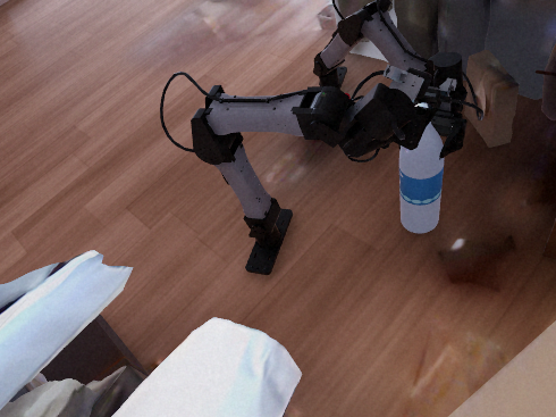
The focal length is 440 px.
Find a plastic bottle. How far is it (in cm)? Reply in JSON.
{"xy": [419, 165], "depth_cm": 88.6}
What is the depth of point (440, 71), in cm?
91.5
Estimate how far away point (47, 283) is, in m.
0.820
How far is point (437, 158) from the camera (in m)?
0.881
